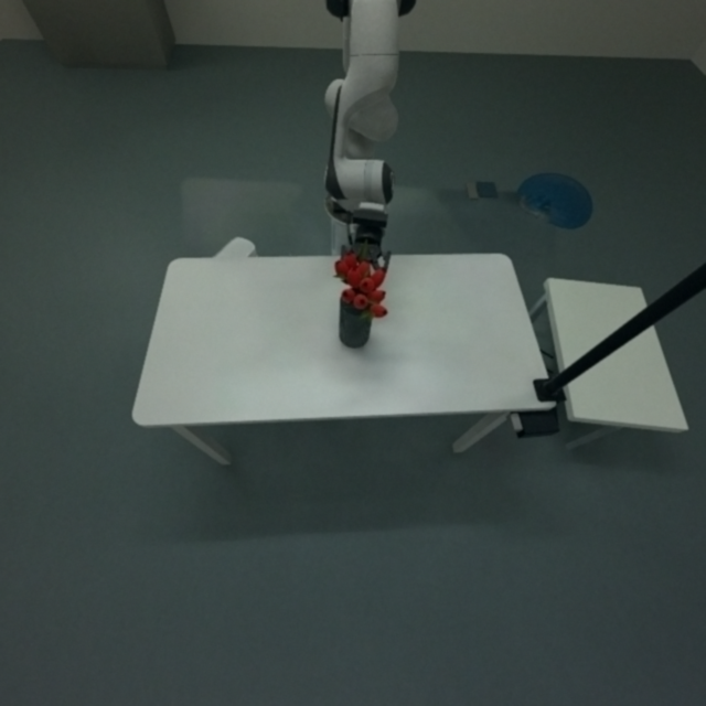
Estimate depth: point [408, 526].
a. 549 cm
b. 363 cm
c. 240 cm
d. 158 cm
d. 158 cm
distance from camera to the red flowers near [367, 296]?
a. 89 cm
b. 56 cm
a. 89 cm
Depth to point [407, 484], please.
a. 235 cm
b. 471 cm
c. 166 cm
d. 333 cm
c. 166 cm
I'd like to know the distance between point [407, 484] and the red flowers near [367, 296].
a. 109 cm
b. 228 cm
a. 109 cm
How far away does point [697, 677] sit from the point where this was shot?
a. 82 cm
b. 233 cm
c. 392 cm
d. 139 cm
d. 139 cm
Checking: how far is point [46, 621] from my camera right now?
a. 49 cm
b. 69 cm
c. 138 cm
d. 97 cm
c. 138 cm
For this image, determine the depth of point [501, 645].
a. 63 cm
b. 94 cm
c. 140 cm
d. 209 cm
c. 140 cm
